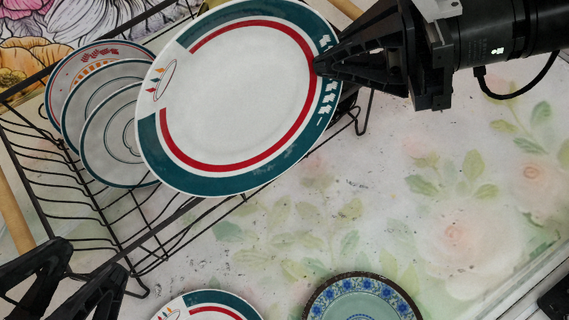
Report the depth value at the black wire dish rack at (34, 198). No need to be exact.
Approx. 46 cm
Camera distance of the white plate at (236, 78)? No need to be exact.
Approx. 30 cm
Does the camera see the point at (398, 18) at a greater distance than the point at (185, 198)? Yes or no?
No
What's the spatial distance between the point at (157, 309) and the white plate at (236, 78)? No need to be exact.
Approx. 37 cm
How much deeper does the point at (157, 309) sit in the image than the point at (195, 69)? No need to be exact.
Approx. 25 cm
